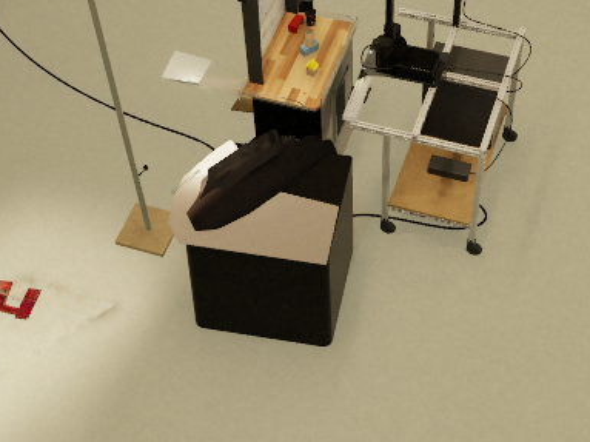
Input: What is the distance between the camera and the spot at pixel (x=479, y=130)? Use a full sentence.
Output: The distance from the camera to the spot at pixel (x=479, y=130) comes out to 3.96 meters.
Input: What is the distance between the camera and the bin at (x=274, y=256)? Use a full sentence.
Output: The distance from the camera to the bin at (x=274, y=256) comes out to 3.41 meters.
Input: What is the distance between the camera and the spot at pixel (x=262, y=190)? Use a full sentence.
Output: The distance from the camera to the spot at pixel (x=262, y=190) comes out to 3.53 meters.
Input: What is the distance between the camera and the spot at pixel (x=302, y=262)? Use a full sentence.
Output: The distance from the camera to the spot at pixel (x=302, y=262) comes out to 3.42 meters.
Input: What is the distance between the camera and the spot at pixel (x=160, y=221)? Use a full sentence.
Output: The distance from the camera to the spot at pixel (x=160, y=221) comes out to 4.10 meters.
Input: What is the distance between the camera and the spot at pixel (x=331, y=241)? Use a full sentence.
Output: The distance from the camera to the spot at pixel (x=331, y=241) comes out to 3.44 meters.
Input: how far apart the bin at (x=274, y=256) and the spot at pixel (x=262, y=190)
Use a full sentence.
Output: distance from the bin at (x=274, y=256) to the spot at pixel (x=262, y=190) is roughly 0.23 meters
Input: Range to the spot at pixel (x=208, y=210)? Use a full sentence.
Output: From the viewpoint of this photo, the spot at pixel (x=208, y=210) is 3.50 meters away.
